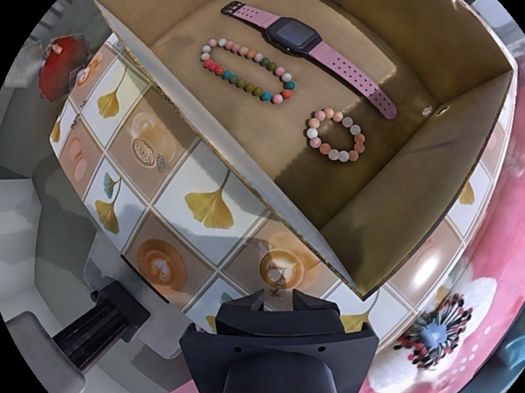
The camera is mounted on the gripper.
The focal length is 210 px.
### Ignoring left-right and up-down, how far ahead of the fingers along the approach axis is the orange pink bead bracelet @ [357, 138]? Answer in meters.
0.006

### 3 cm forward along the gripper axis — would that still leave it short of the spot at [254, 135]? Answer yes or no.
no

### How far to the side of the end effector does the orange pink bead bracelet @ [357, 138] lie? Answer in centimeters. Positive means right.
7.4

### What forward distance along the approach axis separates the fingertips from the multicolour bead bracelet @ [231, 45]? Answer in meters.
0.009

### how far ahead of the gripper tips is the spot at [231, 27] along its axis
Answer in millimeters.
16

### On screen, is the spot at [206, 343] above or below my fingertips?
below

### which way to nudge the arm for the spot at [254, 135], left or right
left

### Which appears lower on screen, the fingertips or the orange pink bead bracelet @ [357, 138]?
the fingertips

